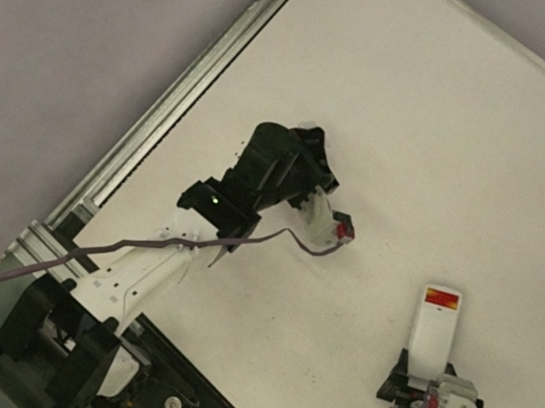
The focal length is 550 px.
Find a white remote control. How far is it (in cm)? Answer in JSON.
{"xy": [432, 339], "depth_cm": 77.8}
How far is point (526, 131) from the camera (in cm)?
84.2
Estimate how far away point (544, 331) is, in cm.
80.4
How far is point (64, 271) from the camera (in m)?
0.935
